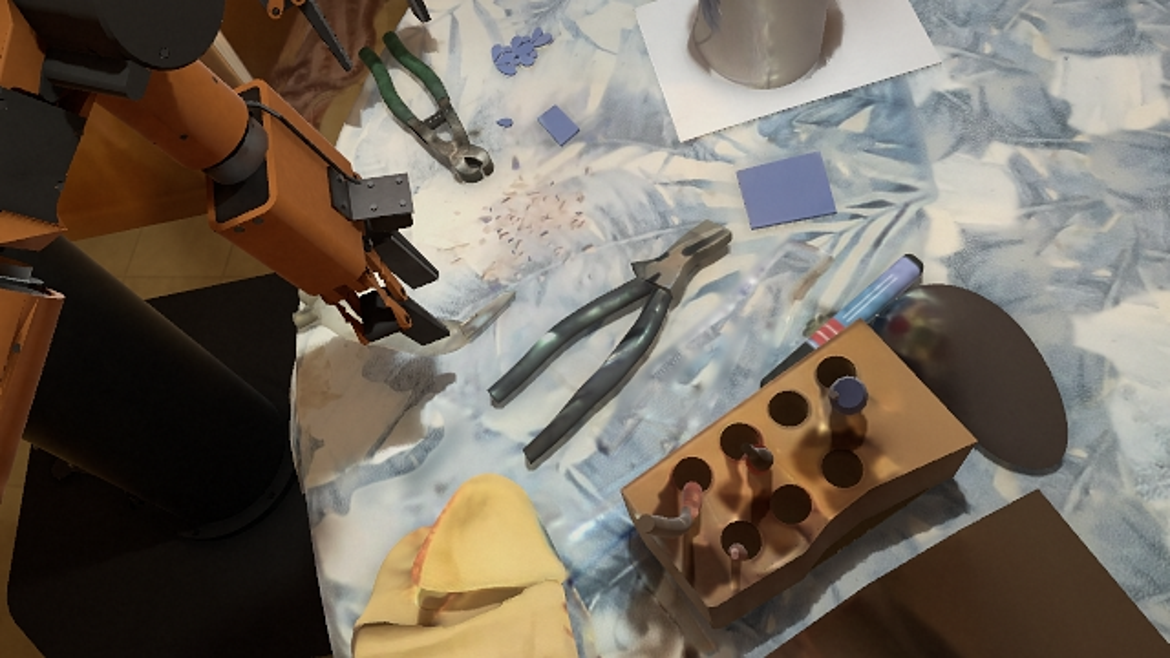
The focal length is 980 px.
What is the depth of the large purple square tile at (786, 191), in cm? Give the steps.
True span ≈ 6.2 cm
Edges: (744, 202), (828, 181)
Span in the image = sqrt((828 - 744)^2 + (202 - 181)^2) = 87 px
Distance from the camera = focal length * true span / span in the image = 980 * 6.2 / 87 = 69.8 cm
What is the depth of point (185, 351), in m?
0.913
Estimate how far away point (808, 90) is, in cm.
74.8
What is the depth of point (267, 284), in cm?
119.7
